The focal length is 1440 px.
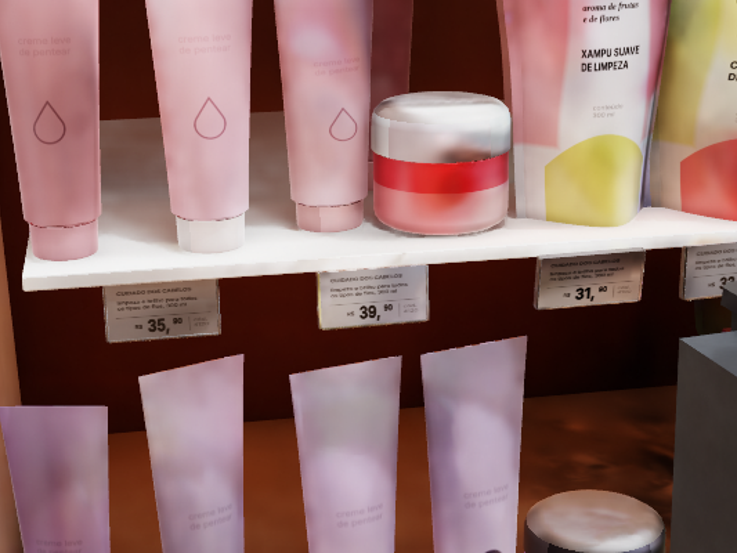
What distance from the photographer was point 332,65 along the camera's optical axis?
32.76 inches

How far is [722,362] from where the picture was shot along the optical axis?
0.655 metres

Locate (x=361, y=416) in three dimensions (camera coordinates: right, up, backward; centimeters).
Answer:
(-0.4, -8.5, -87.1)

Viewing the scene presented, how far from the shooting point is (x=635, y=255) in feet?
2.766

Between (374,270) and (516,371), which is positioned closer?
(374,270)

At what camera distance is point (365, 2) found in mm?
844

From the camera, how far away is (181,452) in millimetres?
863

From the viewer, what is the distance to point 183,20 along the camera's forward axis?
30.90 inches

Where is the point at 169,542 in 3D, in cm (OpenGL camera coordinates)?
(-12.1, -16.2, -87.7)

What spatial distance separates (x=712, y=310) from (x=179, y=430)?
58.5 cm

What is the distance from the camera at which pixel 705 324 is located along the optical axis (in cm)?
128.0

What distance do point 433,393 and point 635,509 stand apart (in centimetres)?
20.6

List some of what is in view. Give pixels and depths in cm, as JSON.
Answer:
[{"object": "purple tube", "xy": [54, 488], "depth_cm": 86.1}, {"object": "lilac tube", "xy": [325, 407], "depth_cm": 86.2}, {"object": "pink tube", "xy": [69, 100], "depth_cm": 78.6}, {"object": "red band pot", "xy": [459, 179], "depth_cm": 83.4}]

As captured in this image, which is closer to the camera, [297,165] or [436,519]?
[297,165]

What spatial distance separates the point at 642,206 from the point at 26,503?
16.45 inches

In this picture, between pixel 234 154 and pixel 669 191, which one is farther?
pixel 669 191

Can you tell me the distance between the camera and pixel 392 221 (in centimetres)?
85.6

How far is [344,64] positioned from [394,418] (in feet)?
0.711
